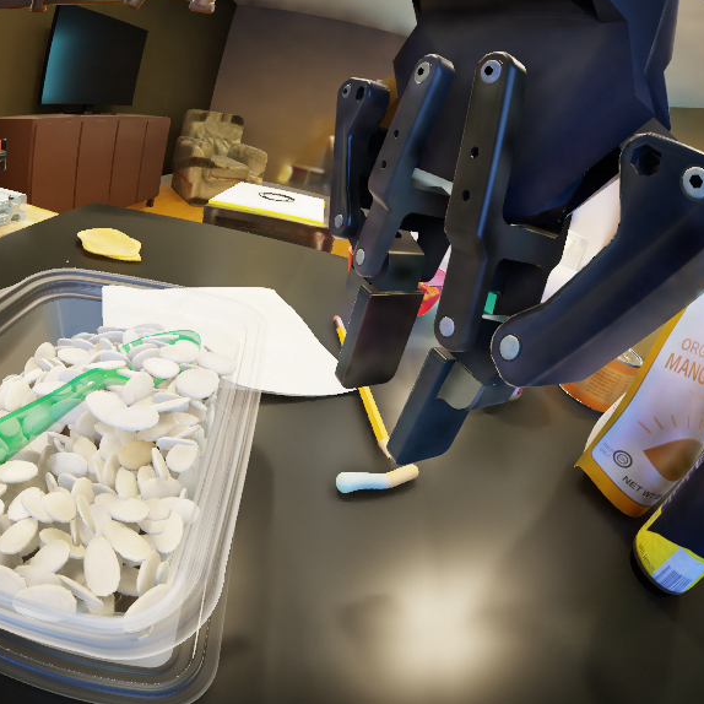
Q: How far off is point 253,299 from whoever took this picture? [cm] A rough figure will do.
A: 38
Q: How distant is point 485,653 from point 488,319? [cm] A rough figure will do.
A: 15
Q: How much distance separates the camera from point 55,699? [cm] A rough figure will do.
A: 8
